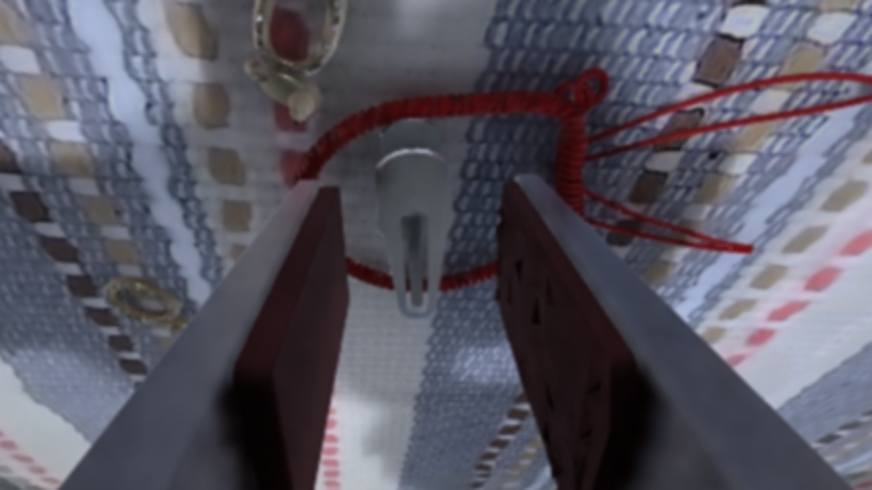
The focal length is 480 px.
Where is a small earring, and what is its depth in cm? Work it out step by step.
Pixel: (288, 80)
Edges: (253, 24), (334, 48)
Size in the image = √((334 − 253)² + (48 − 24)²) = 84 px
Physical size ≈ 1.2 cm
Distance from the camera = focal length × physical size ÷ size in the image = 480 × 1.2 ÷ 84 = 6.9 cm
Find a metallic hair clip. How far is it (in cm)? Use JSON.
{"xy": [425, 172], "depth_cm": 7.4}
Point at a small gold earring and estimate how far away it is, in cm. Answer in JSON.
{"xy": [133, 280], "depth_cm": 11.3}
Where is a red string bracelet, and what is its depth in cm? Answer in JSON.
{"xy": [568, 133], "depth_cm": 8.2}
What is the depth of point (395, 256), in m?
0.093
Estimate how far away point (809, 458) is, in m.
0.027
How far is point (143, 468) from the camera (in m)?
0.027
